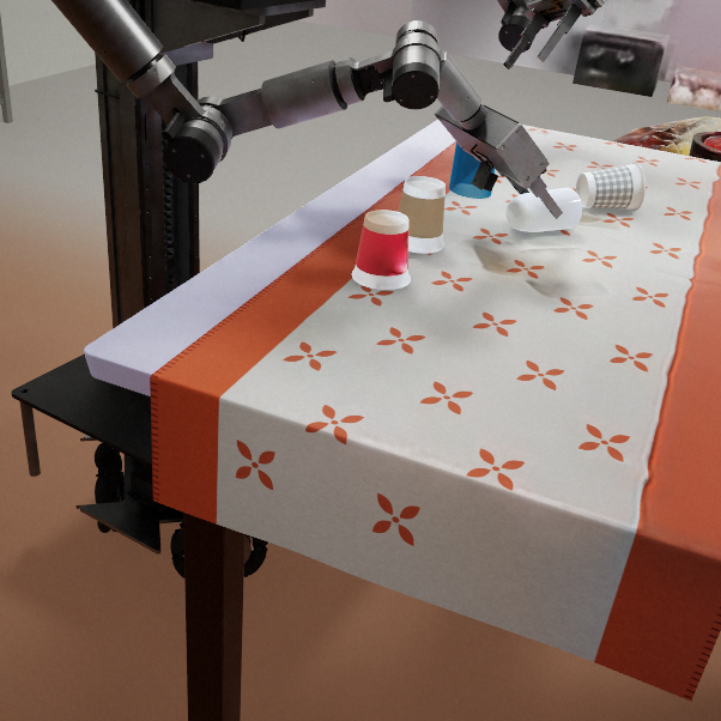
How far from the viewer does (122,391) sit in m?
1.571

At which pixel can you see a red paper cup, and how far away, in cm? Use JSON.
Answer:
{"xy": [391, 237], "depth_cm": 102.5}

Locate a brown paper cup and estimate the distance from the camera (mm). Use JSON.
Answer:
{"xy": [422, 208], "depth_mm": 1133}

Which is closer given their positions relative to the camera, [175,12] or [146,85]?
[146,85]

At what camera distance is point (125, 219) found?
1512mm

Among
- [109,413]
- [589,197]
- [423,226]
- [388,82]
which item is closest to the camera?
[388,82]

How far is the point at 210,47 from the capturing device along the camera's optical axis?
1398 millimetres

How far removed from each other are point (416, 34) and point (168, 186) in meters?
0.617

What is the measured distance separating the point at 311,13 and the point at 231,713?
3.305 ft

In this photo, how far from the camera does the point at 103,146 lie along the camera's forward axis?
1.470m

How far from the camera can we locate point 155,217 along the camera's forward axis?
59.79 inches

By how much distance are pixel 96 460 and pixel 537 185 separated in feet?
3.169

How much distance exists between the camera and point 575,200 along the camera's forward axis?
4.073 feet

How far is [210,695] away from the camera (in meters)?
1.161

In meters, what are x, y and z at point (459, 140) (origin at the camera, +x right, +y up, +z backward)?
(0.136, 0.303, -1.201)

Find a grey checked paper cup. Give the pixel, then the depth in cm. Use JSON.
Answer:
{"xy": [616, 192], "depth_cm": 133.8}

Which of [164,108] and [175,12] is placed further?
[175,12]

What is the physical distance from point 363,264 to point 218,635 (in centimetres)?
50.0

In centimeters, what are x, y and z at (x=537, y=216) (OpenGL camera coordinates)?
(24.7, 20.2, -121.7)

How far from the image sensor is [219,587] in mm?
1054
